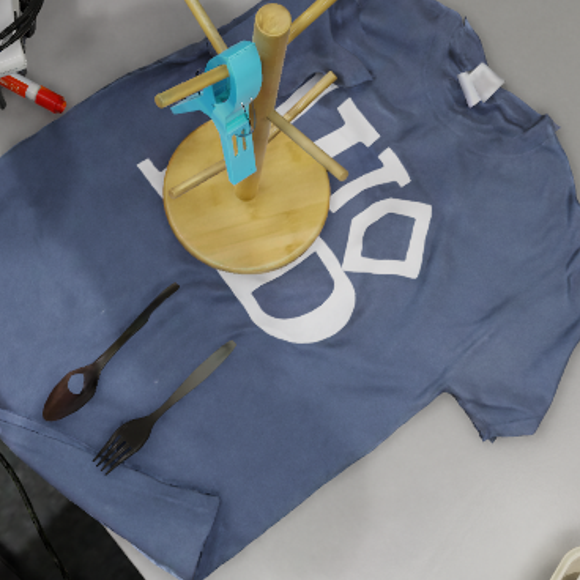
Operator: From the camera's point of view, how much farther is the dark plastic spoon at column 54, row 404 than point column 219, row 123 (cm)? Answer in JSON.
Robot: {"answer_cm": 19.8}
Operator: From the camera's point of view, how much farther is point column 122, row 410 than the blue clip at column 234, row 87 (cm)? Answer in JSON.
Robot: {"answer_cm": 25.2}
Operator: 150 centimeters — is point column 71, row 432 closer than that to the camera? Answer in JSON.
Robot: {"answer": true}
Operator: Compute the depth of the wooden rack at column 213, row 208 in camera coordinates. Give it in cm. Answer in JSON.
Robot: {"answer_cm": 91.6}
